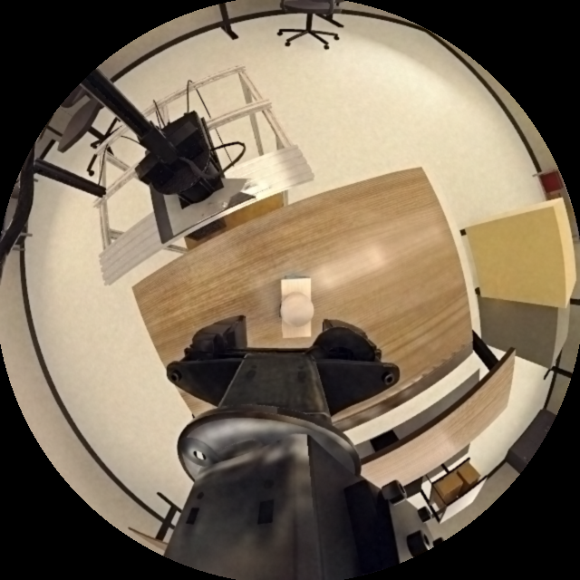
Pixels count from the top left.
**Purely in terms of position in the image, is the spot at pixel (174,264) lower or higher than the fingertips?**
Higher

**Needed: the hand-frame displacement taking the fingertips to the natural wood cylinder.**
Right: 0.010 m, up: 0.007 m, forward: 0.033 m

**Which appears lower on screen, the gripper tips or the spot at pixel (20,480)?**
The spot at pixel (20,480)

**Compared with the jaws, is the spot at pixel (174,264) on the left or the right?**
Left

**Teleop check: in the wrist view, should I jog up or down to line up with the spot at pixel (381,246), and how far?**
Up: 0.090 m

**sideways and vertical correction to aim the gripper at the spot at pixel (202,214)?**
Left: 0.146 m, up: 0.146 m

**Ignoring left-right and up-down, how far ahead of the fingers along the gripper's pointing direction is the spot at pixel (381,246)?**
0.185 m

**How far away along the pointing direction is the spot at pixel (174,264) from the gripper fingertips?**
0.184 m

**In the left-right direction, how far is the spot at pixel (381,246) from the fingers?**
Right: 0.159 m

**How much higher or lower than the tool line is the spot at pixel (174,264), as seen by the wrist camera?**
Up: 0.061 m

